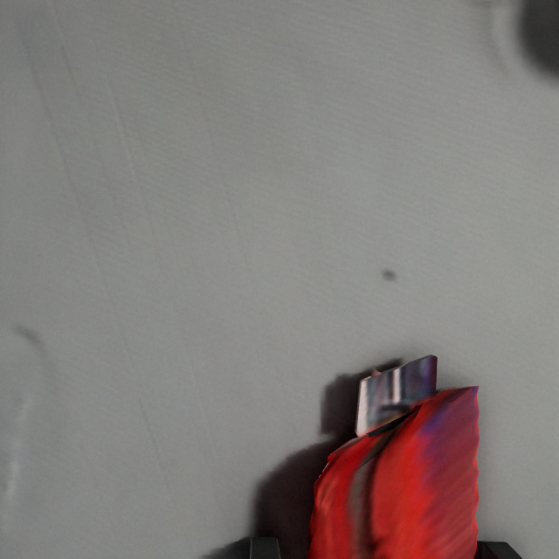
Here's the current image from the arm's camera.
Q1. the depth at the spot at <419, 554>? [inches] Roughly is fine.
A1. I'd say 7 in.

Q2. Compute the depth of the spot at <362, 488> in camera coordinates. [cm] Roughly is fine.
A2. It's roughly 17 cm from the lens.

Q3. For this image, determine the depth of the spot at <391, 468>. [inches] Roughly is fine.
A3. Around 7 in.

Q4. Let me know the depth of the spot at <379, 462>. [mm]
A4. Roughly 168 mm.

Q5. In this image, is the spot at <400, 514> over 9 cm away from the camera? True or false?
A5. true

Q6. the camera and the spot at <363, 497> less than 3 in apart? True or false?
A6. false

